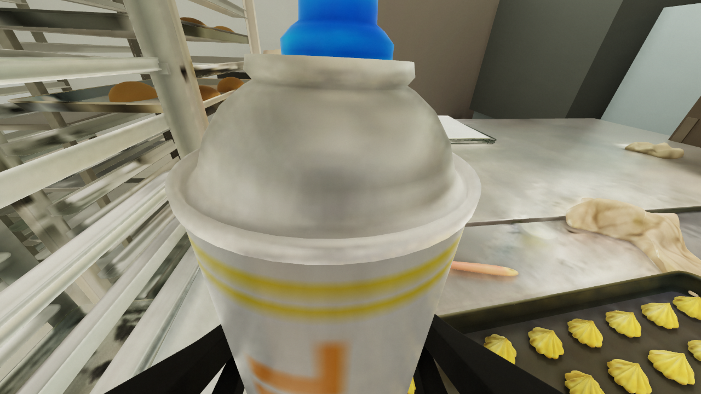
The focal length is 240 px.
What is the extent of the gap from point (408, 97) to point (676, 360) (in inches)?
18.36

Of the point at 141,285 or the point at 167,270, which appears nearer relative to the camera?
the point at 141,285

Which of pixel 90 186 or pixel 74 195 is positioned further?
pixel 90 186

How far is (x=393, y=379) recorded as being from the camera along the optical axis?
55 mm

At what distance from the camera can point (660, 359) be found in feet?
0.896

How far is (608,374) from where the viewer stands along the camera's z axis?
268mm

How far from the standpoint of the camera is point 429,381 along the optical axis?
0.279ft

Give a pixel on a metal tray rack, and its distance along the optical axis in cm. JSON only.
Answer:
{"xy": [162, 66], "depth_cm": 34.4}

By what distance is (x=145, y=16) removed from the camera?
1.046 ft

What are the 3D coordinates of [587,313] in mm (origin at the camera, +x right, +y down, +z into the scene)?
(333, 164, 332)

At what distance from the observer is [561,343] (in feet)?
0.934

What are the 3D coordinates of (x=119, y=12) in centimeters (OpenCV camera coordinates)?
(-80.3, -64.3, 82.4)

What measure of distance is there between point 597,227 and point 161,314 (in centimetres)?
83.5

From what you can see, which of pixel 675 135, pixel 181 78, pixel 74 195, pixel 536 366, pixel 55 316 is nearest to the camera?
pixel 536 366

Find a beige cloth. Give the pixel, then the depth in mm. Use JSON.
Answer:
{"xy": [636, 228], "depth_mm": 482}

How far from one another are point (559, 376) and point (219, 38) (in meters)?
0.948

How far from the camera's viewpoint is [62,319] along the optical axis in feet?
1.862

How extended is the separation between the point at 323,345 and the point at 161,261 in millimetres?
407

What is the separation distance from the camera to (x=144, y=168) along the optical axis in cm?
84.1

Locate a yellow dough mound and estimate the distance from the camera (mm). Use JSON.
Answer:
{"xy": [639, 382], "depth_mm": 250}

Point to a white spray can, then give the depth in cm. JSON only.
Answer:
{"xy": [316, 251], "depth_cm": 2.9}
